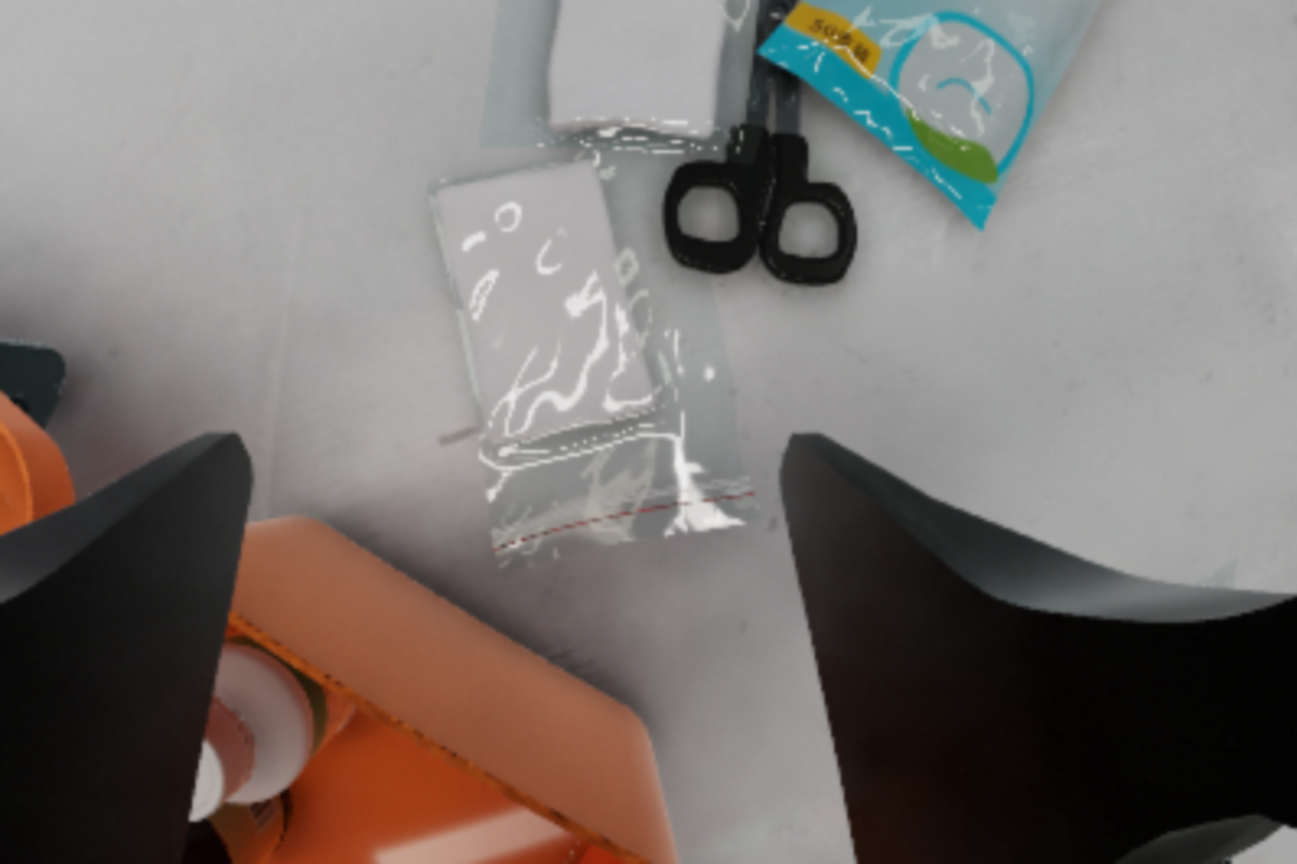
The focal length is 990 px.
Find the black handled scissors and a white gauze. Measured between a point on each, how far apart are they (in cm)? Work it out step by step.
Black handled scissors: pixel (780, 148), depth ≈ 30.2 cm
White gauze: pixel (591, 324), depth ≈ 30.5 cm
Offset across the image ≈ 8.2 cm
Depth offset = 30.5 - 30.2 = 0.3 cm
Total distance = sqrt(offset across the image^2 + depth offset^2) = sqrt(8.2^2 + 0.3^2) = 8.2 cm
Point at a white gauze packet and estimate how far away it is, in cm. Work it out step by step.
Position in the image: (620, 4)
Edge pixels: (496, 21), (765, 41)
Apparent size = sqrt((765 - 496)^2 + (41 - 21)^2) = 270 px
Real size ≈ 8.9 cm
Depth = focal length * real size / apparent size = 990 * 8.9 / 270 = 32.6 cm
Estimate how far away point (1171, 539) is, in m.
0.285
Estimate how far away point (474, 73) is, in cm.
32.1
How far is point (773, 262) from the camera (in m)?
0.298
